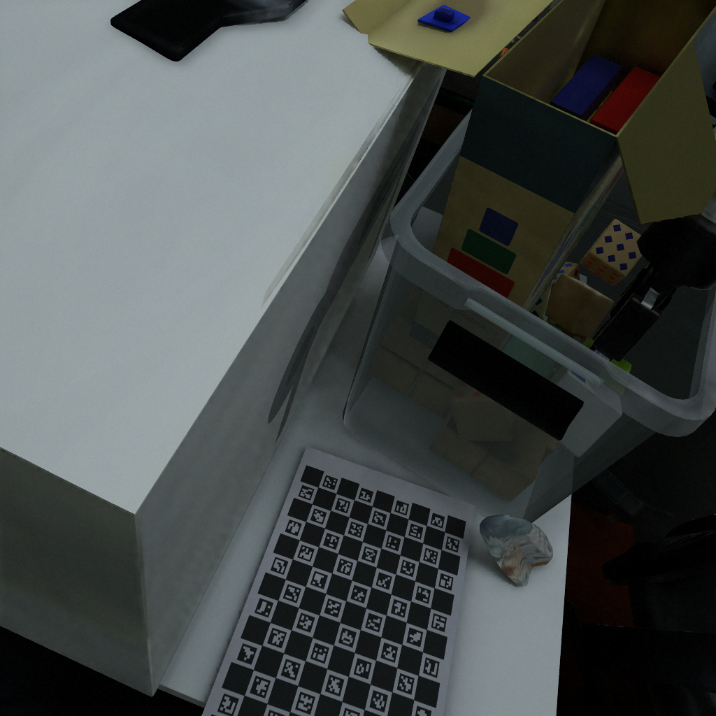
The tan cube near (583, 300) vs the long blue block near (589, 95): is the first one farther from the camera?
yep
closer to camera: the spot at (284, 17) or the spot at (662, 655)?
Going with the spot at (284, 17).
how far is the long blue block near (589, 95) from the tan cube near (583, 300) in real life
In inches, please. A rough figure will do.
I'd say 11in.
